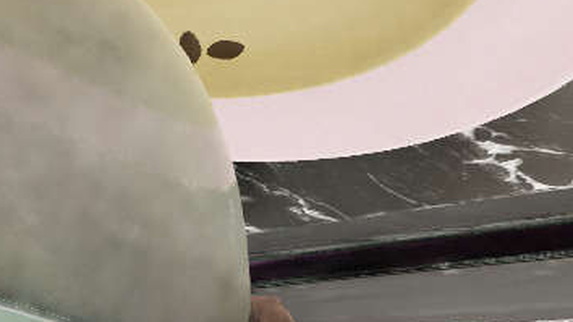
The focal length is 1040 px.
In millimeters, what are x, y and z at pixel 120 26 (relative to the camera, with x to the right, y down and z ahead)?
(-19, -16, 121)

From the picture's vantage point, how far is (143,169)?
11.2 centimetres

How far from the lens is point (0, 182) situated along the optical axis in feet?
0.323

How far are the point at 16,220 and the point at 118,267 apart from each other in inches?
0.47

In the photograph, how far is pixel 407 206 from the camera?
328mm

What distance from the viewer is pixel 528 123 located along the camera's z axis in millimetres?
266

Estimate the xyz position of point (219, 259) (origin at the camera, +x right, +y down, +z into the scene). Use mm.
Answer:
(-8, 12, 121)

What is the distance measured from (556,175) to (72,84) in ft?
0.678

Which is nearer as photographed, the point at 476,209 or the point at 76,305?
the point at 76,305

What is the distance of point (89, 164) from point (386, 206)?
0.758ft

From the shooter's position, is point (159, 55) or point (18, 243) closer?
point (18, 243)

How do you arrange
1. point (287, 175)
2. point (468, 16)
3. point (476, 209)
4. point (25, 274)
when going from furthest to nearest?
point (476, 209), point (287, 175), point (468, 16), point (25, 274)

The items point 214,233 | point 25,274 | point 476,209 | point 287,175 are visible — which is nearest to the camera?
point 25,274

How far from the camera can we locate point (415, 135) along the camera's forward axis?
226 millimetres

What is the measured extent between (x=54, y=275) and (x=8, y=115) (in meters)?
0.017

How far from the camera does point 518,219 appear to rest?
0.349m

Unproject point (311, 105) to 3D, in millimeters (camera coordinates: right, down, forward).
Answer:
(6, -13, 238)

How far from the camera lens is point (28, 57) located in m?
0.107

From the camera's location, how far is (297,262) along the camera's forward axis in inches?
16.22

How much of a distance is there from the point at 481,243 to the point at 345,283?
0.063m

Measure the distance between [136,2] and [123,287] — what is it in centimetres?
4.2

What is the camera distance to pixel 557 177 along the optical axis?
292mm
